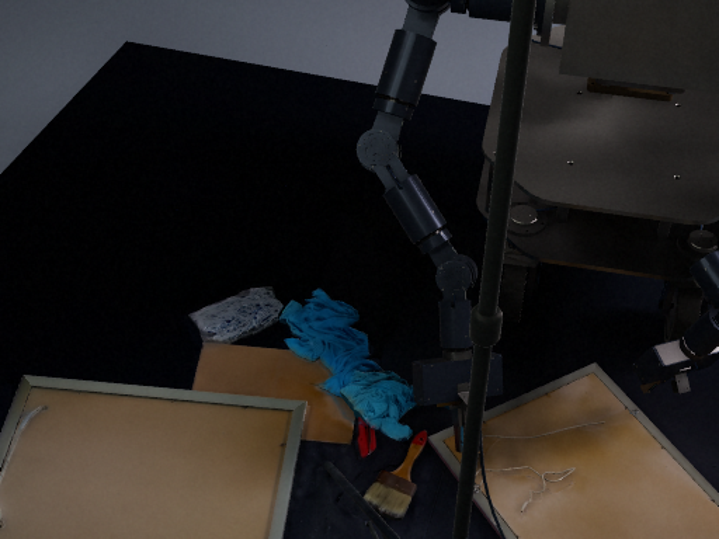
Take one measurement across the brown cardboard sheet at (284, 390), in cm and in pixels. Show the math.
True size ≈ 33.6 cm
Edges: (198, 362), (353, 414)
Apparent size = √((353 − 198)² + (414 − 362)²) = 163 px
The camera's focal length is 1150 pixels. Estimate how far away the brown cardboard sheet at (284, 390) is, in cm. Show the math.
Depth = focal length × true size / apparent size = 1150 × 33.6 / 163 = 237.1 cm
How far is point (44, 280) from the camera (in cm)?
247.6
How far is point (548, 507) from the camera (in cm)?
205.0
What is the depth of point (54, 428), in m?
2.174
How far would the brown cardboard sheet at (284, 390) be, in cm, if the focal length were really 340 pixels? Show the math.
Depth = focal length × true size / apparent size = 340 × 33.6 / 163 = 70.1 cm
